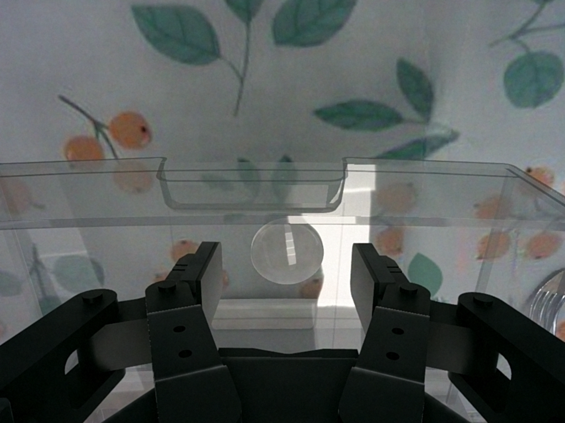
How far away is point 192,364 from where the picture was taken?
0.243 feet

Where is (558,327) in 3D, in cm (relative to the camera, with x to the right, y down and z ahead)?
(19.8, 8.4, 29.1)

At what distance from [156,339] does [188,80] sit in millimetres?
162

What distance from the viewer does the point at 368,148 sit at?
230 millimetres

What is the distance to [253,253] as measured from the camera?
168 millimetres

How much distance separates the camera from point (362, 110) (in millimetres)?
220

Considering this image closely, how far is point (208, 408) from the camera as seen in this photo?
0.198 feet

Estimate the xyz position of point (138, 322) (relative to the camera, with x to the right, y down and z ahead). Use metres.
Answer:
(-0.038, 0.030, 0.108)

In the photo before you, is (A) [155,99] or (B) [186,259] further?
(A) [155,99]

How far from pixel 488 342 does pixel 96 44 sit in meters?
0.211

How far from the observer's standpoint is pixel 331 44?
205 mm

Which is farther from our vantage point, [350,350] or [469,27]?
[469,27]

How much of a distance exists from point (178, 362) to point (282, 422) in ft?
0.071

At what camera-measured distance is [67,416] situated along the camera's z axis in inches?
3.63

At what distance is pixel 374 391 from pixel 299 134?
0.176 metres

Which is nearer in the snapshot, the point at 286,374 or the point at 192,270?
the point at 286,374

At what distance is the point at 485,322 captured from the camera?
98 millimetres
